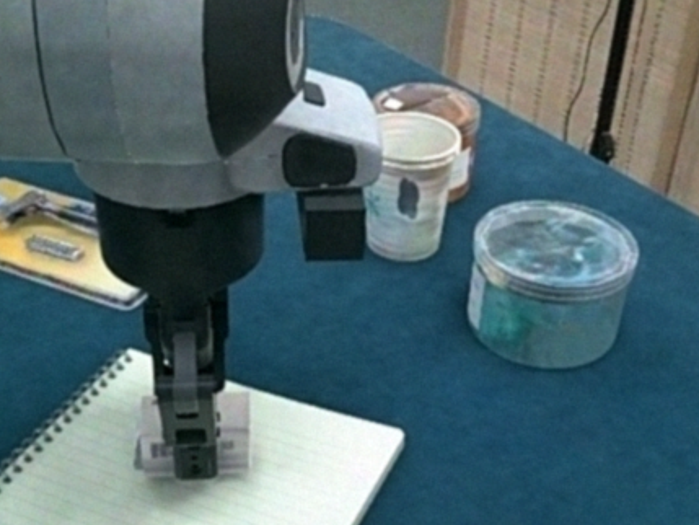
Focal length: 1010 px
What's the as-the-crow-flies distance from the light stand @ (605, 152) to the clear round tub @ (584, 339)?
67.5 cm

Quick sanity check: the light stand @ (605, 152) more than 80 cm out from the camera? Yes or no?
yes

How far is the clear round tub @ (584, 339) from me, looking through this camera?
62.2 cm

how far away is the point at (124, 463) from the camera in this shot
54.0 cm

